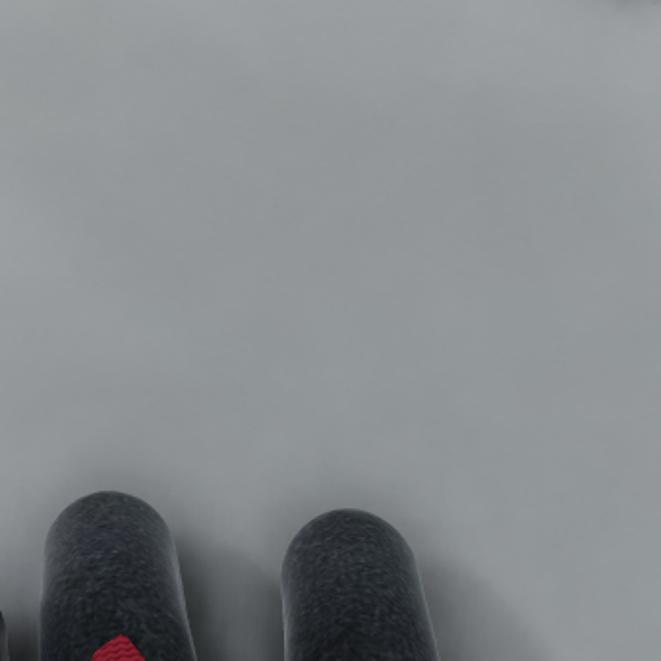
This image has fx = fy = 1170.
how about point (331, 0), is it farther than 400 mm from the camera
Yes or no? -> no
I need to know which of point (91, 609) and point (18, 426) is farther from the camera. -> point (18, 426)
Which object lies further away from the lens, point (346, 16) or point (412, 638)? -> point (346, 16)
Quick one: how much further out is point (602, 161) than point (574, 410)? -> approx. 43 mm
